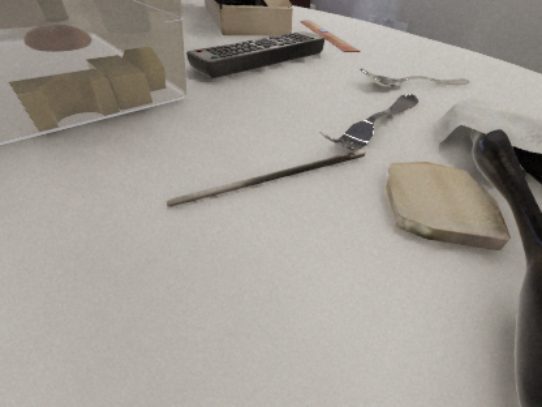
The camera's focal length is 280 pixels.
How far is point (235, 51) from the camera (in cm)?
34.2
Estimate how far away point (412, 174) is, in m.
0.20
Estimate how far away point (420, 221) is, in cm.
16.4
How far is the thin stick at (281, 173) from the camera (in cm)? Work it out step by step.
Physical span ≈ 14.7 cm
Edge pixels: (166, 203), (364, 152)
Span in pixels = √((364 − 166)² + (203 − 152)²) = 204 px
Distance from the camera = focal length × physical span ÷ span in pixels = 280 × 14.7 ÷ 204 = 20.2 cm
